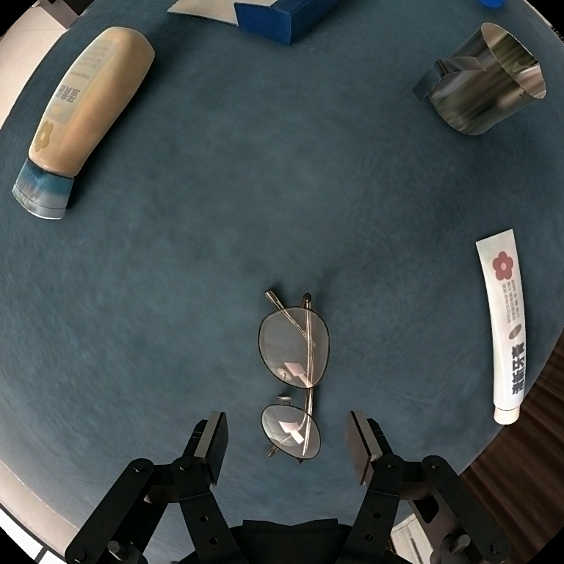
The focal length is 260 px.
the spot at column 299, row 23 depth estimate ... 12 cm
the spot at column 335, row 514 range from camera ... 20 cm
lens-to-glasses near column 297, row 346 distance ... 15 cm
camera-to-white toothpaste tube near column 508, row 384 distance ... 15 cm
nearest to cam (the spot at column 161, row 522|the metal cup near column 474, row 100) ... The metal cup near column 474, row 100
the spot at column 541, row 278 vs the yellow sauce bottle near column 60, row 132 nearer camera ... The yellow sauce bottle near column 60, row 132
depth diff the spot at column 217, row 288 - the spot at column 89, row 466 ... -3 cm
